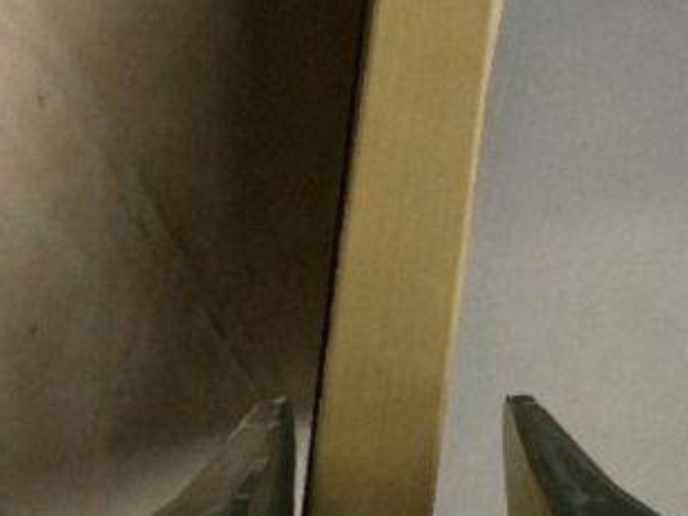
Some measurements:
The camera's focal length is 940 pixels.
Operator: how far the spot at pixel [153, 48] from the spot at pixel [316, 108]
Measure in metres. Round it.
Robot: About 0.12 m
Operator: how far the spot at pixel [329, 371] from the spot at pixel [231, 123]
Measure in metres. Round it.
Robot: About 0.12 m
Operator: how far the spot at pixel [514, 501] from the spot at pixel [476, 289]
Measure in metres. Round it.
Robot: About 0.61 m
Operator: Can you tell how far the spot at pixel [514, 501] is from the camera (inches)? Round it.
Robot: About 5 in
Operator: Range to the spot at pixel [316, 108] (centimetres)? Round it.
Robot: About 30 cm
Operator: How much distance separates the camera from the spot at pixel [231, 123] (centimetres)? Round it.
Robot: About 24 cm
